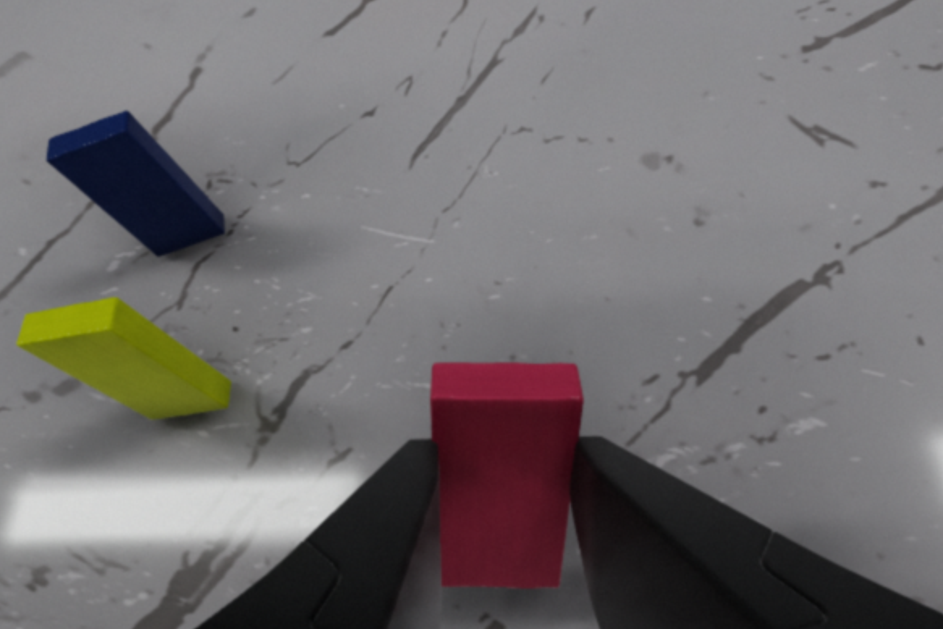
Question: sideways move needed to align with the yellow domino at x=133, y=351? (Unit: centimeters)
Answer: left: 6.4 centimeters

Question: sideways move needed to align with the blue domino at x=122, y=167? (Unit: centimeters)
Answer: left: 7.7 centimeters

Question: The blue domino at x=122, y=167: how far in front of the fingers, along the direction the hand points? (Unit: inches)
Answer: 2.8 inches

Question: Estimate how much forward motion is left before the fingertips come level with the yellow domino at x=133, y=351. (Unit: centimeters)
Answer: 3.7 centimeters

